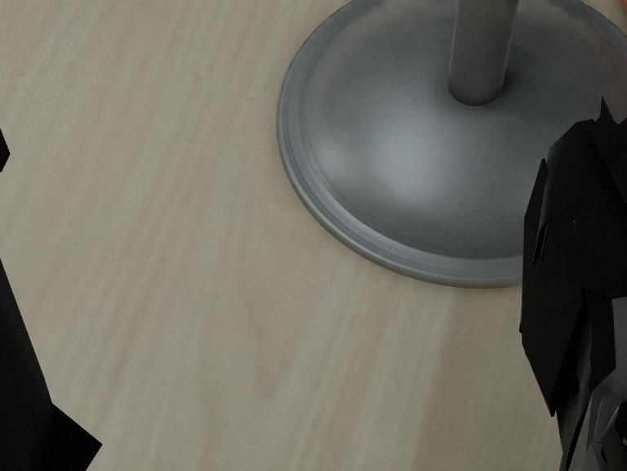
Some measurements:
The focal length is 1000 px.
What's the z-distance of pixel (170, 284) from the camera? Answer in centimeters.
Approximately 35.8 cm.
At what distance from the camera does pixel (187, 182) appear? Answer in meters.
The camera is 0.381 m from pixel (187, 182).
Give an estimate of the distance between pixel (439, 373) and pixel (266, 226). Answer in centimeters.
I get 8.4 cm.
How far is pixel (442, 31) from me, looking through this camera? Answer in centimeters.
Maybe 39.1 cm.
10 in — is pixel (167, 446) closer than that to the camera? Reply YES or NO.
NO.
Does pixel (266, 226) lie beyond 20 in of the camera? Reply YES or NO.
NO.
